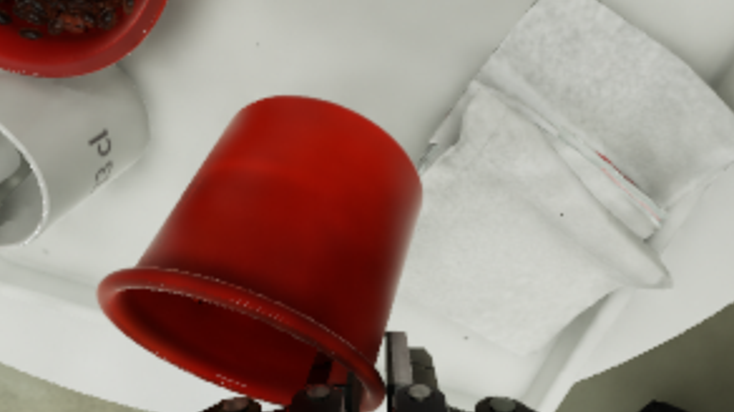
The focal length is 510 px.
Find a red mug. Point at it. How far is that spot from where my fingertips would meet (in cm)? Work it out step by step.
Where the fingertips would meet: pixel (373, 363), depth ≈ 16.6 cm
Red mug: pixel (323, 194), depth ≈ 15.0 cm
Forward = object depth - fingertip depth = 15.0 - 16.6 = -1.6 cm
Right of the fingertips ≈ -1.5 cm
Down from the fingertips ≈ -5.4 cm
Distance = √(forward² + right² + down²) = √((-1.6)² + (-1.5)² + (-5.4)²) = 5.8 cm
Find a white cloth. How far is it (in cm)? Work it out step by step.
Location: (503, 229)
Edge pixels: (469, 328), (667, 47)
Size in pixels = √((667 - 469)² + (328 - 47)²) = 344 px
Actual size ≈ 20.5 cm
Distance from the camera = focal length × actual size / size in pixels = 510 × 20.5 / 344 = 30.4 cm
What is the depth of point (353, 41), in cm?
28.7
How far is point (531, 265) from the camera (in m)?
0.32
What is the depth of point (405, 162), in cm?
17.6
